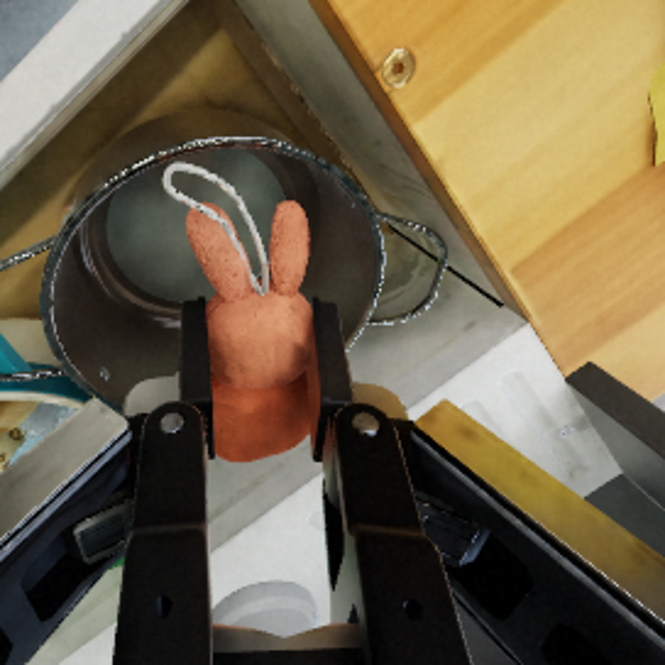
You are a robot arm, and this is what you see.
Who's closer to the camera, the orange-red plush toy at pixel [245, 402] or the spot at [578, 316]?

orange-red plush toy at pixel [245, 402]

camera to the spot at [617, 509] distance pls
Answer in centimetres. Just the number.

24.1

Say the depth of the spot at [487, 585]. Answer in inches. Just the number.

3.9

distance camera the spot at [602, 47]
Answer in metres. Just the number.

0.113

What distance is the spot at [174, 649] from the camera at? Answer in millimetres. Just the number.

55

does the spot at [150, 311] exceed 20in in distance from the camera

nope

